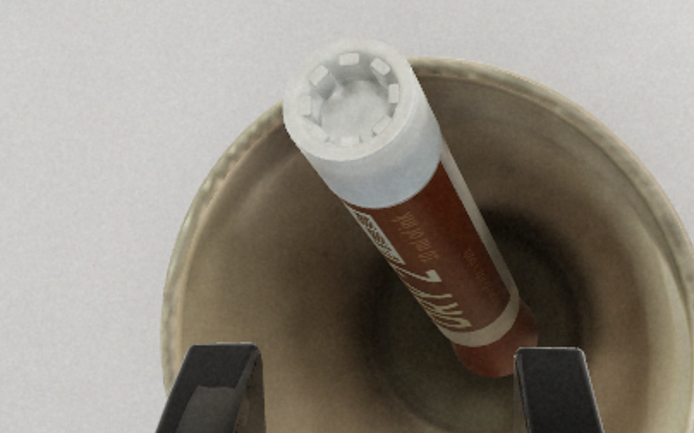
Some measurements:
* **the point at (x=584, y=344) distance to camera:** 26.4 centimeters
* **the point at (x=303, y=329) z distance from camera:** 23.8 centimeters
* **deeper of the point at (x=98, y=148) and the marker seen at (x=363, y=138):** the point at (x=98, y=148)
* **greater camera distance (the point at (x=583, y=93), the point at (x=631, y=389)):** the point at (x=583, y=93)
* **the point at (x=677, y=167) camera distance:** 26.7 centimeters
